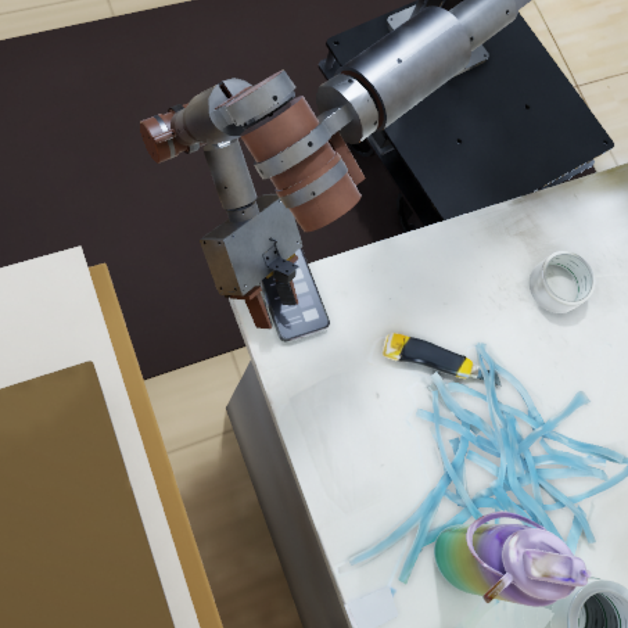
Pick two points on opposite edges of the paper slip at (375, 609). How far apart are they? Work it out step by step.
Physical size ≈ 5.9 cm
Endpoints: (354, 619), (393, 601)
Size in pixels = √((393 - 354)² + (619 - 601)²) = 43 px
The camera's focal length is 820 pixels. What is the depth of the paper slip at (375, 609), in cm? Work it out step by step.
Depth = focal length × physical size / size in pixels = 820 × 5.9 / 43 = 112.5 cm
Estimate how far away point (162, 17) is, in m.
2.19
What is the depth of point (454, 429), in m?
1.20
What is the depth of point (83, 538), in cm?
69.6
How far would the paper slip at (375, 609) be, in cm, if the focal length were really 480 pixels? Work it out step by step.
Depth = focal length × physical size / size in pixels = 480 × 5.9 / 43 = 65.9 cm
